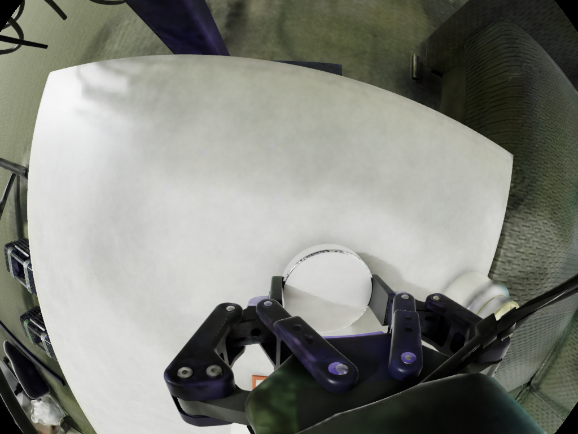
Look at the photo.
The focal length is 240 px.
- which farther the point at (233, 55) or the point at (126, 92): The point at (233, 55)
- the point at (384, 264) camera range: 7 inches
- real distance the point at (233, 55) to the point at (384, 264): 26 inches
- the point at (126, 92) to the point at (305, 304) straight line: 9 inches
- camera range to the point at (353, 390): 2 inches
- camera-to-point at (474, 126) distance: 12 inches
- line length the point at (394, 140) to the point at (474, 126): 12 inches
